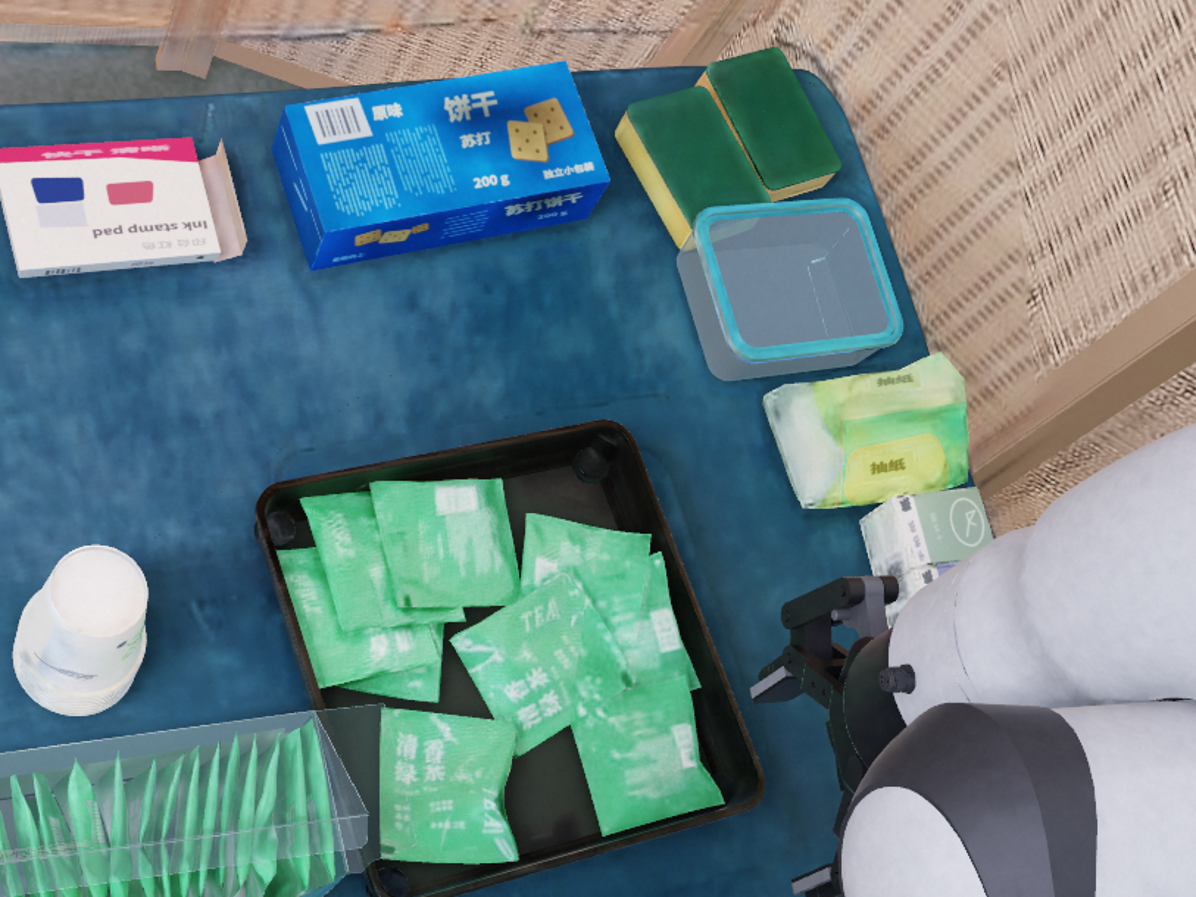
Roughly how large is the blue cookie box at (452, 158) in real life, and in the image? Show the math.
Actual size: about 22.0 cm
Edges: (284, 191), (592, 132)
Size in the image = sqrt((592 - 284)^2 + (191 - 132)^2) = 314 px
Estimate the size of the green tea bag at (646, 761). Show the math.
Actual size: about 8.6 cm
Edges: (626, 690), (663, 818)
Size in the image = sqrt((663 - 626)^2 + (818 - 690)^2) = 133 px
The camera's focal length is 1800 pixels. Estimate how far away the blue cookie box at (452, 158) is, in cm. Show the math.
Depth = focal length * actual size / size in the image = 1800 * 22.0 / 314 = 126.1 cm
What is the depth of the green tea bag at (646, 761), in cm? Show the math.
Depth = focal length * actual size / size in the image = 1800 * 8.6 / 133 = 116.4 cm
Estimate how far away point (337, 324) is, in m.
1.20
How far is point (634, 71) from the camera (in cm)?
133.8
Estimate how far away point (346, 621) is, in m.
1.10
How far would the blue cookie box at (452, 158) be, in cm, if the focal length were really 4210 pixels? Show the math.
Depth = focal length * actual size / size in the image = 4210 * 22.0 / 314 = 295.0 cm
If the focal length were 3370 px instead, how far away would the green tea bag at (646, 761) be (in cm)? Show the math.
Depth = focal length * actual size / size in the image = 3370 * 8.6 / 133 = 217.9 cm
